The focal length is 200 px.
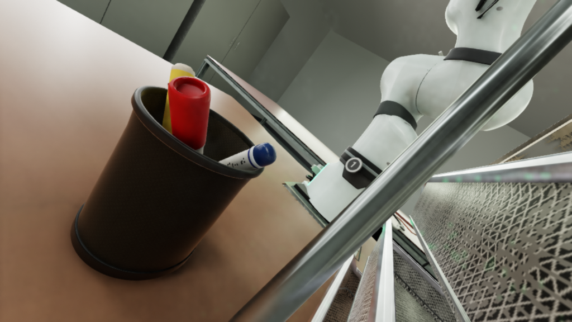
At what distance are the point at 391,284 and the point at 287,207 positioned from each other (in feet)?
0.965

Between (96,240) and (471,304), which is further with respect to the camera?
(96,240)

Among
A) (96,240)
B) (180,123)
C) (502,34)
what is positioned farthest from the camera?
(502,34)

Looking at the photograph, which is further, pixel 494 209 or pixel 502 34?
pixel 502 34

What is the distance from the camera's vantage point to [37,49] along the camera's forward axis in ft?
0.848

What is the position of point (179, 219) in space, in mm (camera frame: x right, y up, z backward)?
(-61, -34, -118)

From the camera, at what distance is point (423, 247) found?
127 millimetres

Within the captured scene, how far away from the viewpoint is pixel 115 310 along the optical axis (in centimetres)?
11.4

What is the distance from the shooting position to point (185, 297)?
14.3cm

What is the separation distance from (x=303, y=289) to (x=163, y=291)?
5.28 inches

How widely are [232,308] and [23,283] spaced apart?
0.117 m

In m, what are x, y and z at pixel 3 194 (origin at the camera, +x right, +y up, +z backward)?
(-0.169, -0.020, -0.122)

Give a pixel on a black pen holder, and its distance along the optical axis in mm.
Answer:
(156, 230), 117 mm

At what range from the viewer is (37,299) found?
0.099m

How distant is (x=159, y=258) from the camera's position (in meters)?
0.130

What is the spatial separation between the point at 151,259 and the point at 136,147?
0.072 m

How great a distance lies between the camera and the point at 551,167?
4.9 cm

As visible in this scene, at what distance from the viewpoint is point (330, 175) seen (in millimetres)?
445
